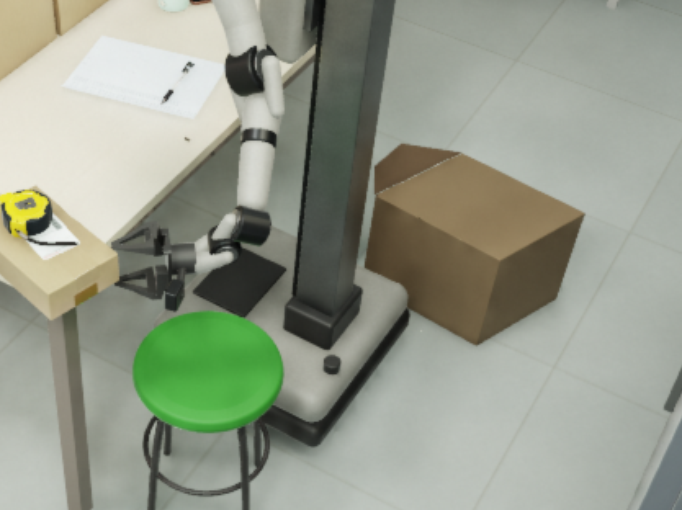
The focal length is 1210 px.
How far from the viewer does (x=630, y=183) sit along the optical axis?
3.65 metres

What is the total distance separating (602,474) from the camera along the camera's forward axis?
112.93 inches

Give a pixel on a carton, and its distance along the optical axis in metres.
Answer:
(498, 241), 2.941 metres

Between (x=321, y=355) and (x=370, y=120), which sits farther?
(x=321, y=355)

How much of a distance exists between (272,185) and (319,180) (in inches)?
38.38

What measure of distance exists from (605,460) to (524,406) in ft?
0.76

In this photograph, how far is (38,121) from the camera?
8.039 ft

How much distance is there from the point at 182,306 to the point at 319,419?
0.43 m

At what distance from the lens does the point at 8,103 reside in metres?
2.48

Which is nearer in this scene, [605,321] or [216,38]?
[216,38]

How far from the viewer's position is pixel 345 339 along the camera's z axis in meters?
2.85

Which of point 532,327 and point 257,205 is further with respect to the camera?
point 532,327

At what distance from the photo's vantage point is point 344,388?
9.180 feet

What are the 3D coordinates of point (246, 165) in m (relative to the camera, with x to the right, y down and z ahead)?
(-0.167, -0.157, 2.131)

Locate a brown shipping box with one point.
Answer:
(72,283)

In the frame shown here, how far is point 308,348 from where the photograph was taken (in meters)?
2.81

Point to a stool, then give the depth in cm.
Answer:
(216, 373), 237.9 cm

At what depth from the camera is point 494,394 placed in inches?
118.59

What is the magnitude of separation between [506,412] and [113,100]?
1217mm

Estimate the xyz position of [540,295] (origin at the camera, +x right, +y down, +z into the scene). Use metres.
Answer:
(0.519, 0.105, 3.182)
